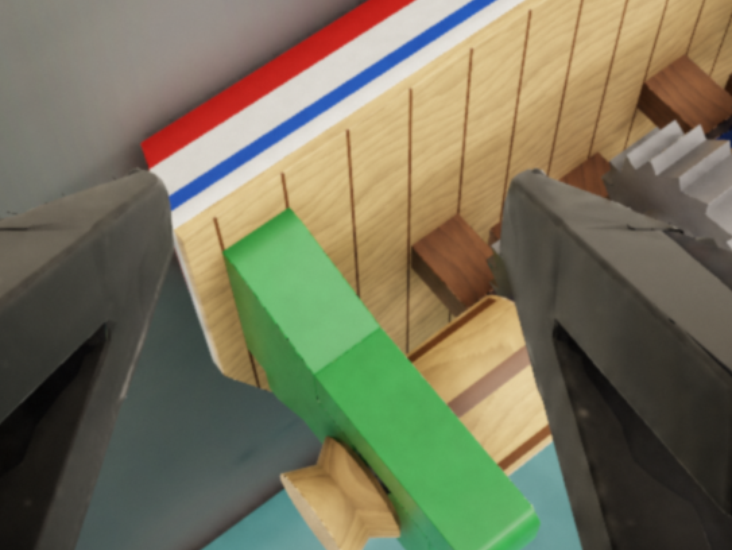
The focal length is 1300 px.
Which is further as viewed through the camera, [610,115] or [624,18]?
[610,115]

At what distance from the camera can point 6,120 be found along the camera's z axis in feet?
1.015

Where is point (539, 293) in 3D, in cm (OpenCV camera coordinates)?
(1.9, 0.2, 14.6)

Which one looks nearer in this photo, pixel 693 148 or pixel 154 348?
pixel 693 148

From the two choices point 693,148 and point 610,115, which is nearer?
point 693,148

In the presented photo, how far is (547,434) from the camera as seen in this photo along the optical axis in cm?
36.0

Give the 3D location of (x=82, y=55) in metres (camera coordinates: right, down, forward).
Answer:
(-0.068, -0.052, 0.309)

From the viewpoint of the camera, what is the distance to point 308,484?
0.347 metres

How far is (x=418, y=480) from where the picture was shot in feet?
1.063

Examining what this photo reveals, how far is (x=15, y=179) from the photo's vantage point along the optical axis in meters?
0.329

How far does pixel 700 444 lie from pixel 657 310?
13mm

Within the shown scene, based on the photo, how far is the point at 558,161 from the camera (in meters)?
0.456

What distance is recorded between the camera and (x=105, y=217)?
137mm

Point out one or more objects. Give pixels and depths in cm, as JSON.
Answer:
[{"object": "toy ship windlass", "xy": [674, 173], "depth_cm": 36.9}]

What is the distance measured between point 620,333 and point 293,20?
0.834ft

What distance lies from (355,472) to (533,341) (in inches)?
7.91

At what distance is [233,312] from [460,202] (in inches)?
3.61

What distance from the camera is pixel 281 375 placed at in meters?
0.380
